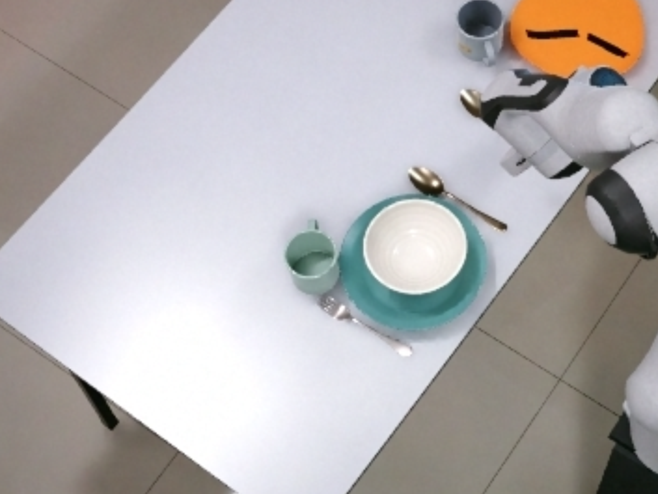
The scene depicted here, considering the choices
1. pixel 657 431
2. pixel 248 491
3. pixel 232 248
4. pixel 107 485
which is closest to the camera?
pixel 657 431

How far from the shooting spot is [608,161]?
1.709m

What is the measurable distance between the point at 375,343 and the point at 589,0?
76.5cm

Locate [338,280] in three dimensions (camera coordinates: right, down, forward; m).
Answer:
(0.016, 0.056, 2.325)

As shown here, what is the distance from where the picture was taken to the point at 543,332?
3047 millimetres

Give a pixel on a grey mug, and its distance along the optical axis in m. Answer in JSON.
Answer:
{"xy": [476, 28], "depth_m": 2.499}

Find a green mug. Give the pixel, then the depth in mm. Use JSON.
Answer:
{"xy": [310, 248], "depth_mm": 2335}

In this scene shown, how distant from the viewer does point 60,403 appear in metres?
3.080

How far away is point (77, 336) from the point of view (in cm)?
232.5

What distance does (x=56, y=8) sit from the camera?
3.510 meters

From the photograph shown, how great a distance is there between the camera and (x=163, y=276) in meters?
2.355

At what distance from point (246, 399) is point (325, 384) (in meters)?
0.129

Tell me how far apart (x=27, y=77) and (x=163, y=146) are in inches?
43.28

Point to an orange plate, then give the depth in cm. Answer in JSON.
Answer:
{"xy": [586, 23], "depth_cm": 248.1}

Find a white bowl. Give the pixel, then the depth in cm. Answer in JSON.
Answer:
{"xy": [422, 232], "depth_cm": 231.7}

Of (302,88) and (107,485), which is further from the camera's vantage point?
(107,485)

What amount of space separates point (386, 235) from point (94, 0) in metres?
1.510

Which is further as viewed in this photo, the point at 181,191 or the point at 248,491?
the point at 181,191

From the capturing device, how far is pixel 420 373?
88.39 inches

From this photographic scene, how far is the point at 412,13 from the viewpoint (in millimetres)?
2528

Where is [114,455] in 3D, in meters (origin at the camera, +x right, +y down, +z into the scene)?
(-0.462, 0.451, 3.020)
